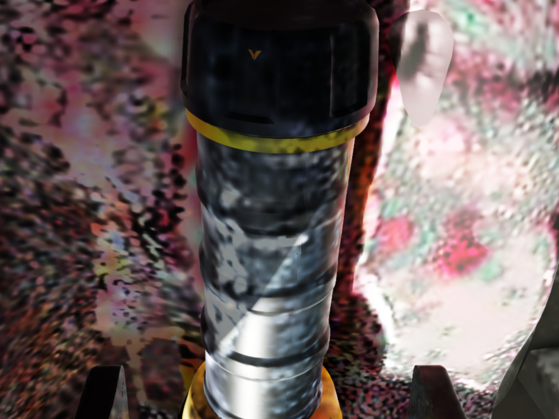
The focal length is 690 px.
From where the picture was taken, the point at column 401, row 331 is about 262 millimeters away.
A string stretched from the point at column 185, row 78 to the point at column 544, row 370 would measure 345 millimeters.
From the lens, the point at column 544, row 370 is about 438 millimeters away.
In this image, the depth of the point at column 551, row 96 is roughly 208 millimeters.
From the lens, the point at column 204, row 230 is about 204 millimeters away.
